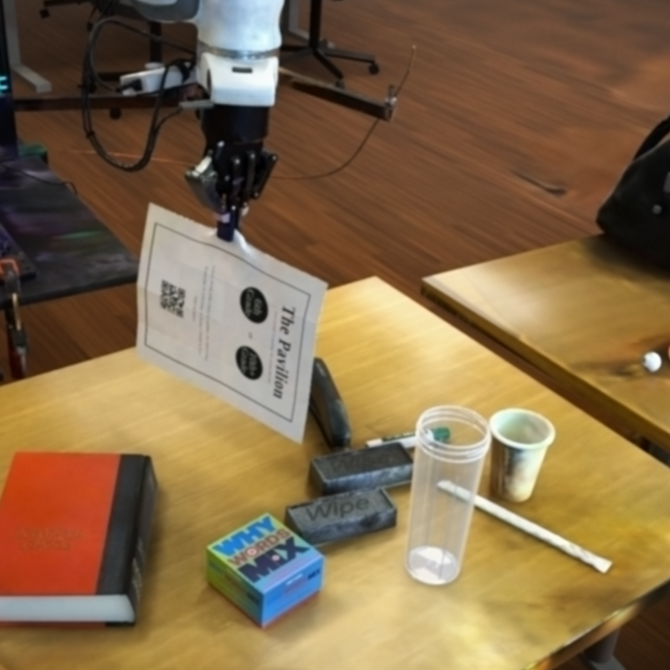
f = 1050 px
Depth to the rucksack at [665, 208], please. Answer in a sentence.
From the look of it, the rucksack at [665, 208] is 1.81 meters from the camera.

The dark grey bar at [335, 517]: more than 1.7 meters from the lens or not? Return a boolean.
false

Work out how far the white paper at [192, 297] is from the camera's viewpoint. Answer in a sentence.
The range from the camera to the white paper at [192, 297] is 1.29 meters.

